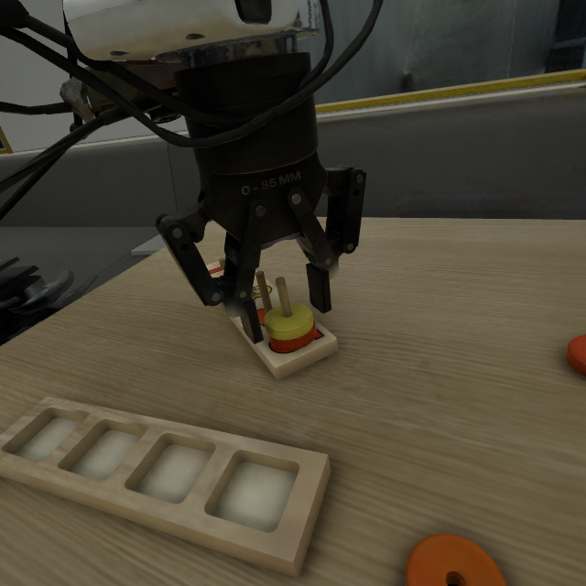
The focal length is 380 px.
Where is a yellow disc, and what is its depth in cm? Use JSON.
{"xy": [302, 312], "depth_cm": 28.7}
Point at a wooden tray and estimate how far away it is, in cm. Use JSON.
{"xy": [135, 467], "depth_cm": 21.3}
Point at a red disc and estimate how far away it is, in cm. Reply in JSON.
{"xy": [293, 343], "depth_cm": 27.9}
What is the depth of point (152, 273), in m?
0.484
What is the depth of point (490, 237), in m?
0.421
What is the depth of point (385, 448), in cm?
21.5
